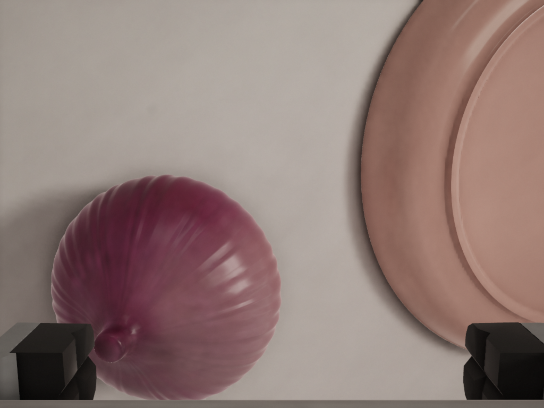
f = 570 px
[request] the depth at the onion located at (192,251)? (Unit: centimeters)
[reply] 16.3 cm.
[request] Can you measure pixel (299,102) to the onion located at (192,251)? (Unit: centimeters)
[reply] 8.8 cm.
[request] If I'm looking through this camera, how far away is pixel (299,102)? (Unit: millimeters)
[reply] 224 mm.
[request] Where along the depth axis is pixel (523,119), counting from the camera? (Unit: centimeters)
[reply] 22.7 cm.
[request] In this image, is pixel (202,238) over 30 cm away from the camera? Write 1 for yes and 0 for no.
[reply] 0
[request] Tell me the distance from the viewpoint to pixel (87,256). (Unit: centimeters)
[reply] 16.7 cm.
